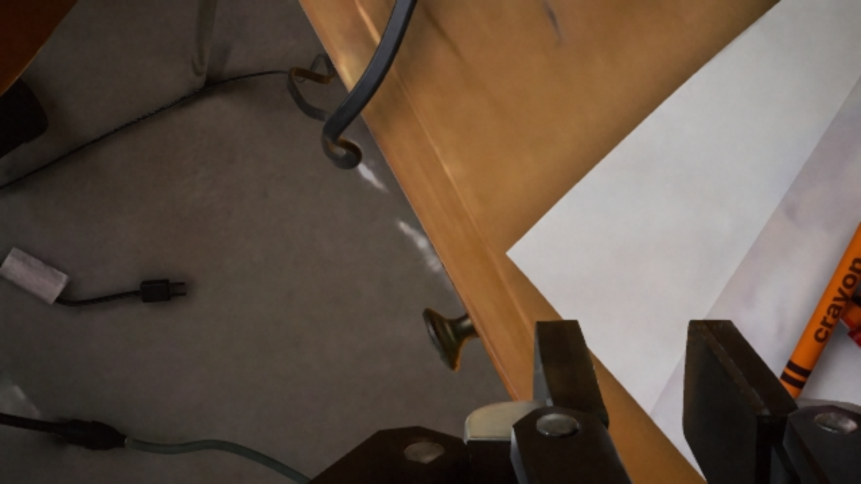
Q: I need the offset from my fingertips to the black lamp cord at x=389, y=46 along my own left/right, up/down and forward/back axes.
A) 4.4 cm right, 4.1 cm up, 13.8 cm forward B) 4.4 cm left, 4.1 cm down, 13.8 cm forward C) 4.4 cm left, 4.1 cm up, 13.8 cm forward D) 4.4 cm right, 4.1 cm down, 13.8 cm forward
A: C)
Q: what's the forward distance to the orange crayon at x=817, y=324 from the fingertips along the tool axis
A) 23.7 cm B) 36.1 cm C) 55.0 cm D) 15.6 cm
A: D)
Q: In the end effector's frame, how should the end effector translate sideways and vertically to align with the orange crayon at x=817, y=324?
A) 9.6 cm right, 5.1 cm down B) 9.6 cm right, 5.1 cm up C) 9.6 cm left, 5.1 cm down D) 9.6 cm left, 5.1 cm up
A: A)
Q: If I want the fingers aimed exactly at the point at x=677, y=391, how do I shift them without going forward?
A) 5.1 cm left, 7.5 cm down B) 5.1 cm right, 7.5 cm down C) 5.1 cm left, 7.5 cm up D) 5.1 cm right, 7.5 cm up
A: B)
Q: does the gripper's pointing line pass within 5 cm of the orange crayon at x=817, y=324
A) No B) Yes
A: A)
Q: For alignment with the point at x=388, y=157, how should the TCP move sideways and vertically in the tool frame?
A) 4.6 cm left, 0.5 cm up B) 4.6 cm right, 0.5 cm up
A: A)
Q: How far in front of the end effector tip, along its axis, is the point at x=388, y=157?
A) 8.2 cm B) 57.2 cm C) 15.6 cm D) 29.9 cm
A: C)
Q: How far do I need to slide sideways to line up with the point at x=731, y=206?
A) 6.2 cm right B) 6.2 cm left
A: A)
